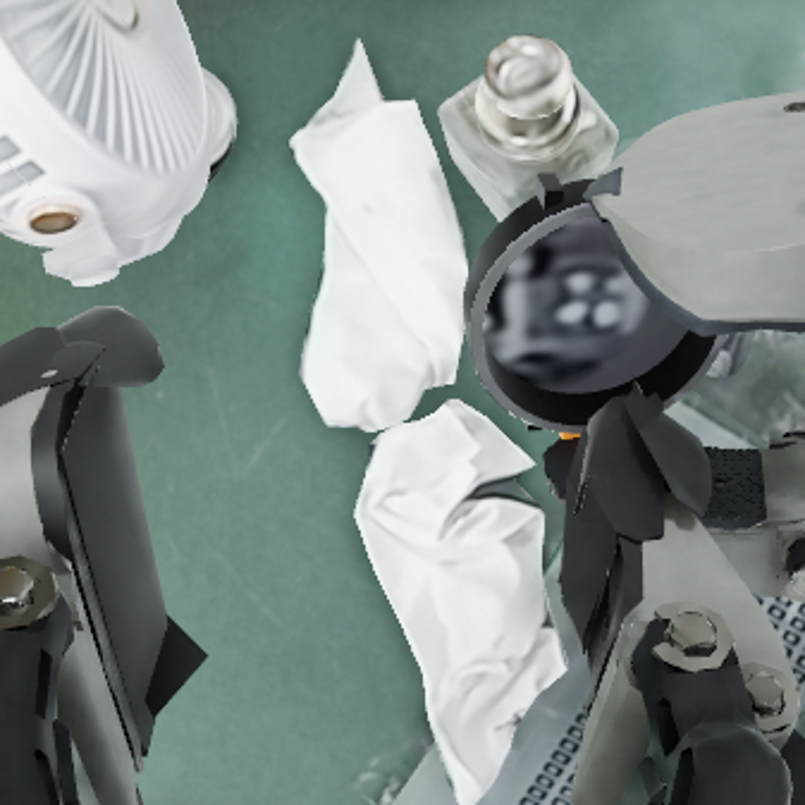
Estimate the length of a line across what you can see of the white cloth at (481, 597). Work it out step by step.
Real size: about 6.0 cm
Edges: (401, 626), (542, 577)
Size in pixels = sqrt((542 - 401)^2 + (626 - 577)^2) = 149 px
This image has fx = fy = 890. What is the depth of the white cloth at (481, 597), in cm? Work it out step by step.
Depth = focal length * real size / size in pixels = 890 * 6.0 / 149 = 35.8 cm
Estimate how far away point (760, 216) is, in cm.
10.3
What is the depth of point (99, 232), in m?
0.26
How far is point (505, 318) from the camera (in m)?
0.16
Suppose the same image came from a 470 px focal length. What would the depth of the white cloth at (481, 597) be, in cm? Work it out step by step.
Depth = focal length * real size / size in pixels = 470 * 6.0 / 149 = 18.9 cm
